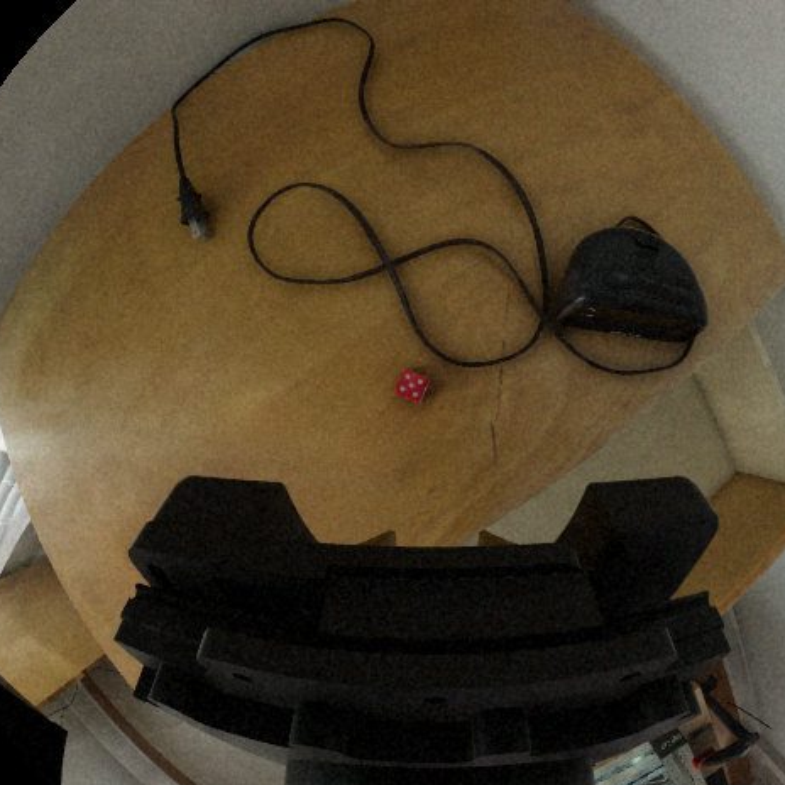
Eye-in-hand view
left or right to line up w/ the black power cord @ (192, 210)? left
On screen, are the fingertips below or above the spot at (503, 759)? above
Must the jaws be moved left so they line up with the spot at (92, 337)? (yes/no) yes
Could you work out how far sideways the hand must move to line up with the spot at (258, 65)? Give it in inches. 6.6in left
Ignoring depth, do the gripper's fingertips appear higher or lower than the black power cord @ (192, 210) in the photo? lower
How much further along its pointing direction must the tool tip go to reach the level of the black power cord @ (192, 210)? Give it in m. approx. 0.139m
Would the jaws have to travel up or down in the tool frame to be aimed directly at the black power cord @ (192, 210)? up
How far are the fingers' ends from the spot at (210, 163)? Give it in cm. approx. 32.4cm
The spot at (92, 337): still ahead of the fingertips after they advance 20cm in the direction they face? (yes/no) no
